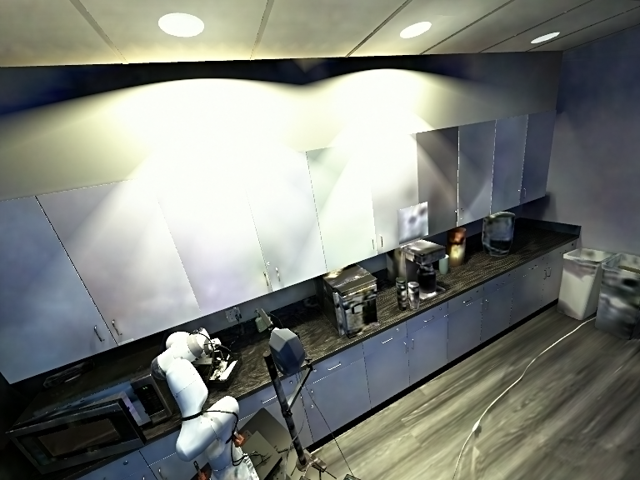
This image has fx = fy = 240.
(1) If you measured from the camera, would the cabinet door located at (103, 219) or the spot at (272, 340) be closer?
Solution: the spot at (272, 340)
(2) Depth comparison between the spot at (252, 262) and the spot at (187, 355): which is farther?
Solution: the spot at (252, 262)
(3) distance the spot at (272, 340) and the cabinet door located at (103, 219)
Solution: roughly 111.5 cm
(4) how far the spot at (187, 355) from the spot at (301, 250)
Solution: roughly 91.5 cm
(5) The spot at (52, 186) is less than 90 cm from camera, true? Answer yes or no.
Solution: no
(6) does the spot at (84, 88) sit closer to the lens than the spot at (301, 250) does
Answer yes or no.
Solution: yes
